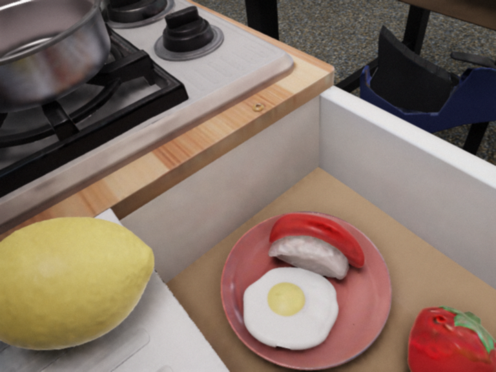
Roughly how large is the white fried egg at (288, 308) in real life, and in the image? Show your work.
Real size ≈ 5.4 cm
Edge pixels: (243, 308), (338, 308)
Apparent size = 338 - 243 = 95 px
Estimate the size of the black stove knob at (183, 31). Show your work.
Real size ≈ 3.3 cm
Edge pixels: (162, 39), (208, 22)
Apparent size = √((208 - 162)² + (39 - 22)²) = 49 px
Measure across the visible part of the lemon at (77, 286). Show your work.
Real size ≈ 4.2 cm
Edge pixels: (77, 217), (77, 345)
Apparent size = 345 - 217 = 128 px
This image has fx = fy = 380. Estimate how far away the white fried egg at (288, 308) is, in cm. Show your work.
Distance = focal length × real size / apparent size = 380 × 5.4 / 95 = 21.6 cm
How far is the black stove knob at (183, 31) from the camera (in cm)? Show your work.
Distance = focal length × real size / apparent size = 380 × 3.3 / 49 = 25.6 cm
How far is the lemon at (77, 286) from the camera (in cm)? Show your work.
Distance = focal length × real size / apparent size = 380 × 4.2 / 128 = 12.5 cm
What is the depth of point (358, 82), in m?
0.864
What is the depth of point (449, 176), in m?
0.201
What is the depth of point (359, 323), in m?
0.213
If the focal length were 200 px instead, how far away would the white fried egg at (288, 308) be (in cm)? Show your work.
Distance = focal length × real size / apparent size = 200 × 5.4 / 95 = 11.4 cm
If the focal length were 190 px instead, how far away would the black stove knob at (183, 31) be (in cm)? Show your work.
Distance = focal length × real size / apparent size = 190 × 3.3 / 49 = 12.8 cm
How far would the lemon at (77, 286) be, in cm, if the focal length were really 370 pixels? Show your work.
Distance = focal length × real size / apparent size = 370 × 4.2 / 128 = 12.1 cm
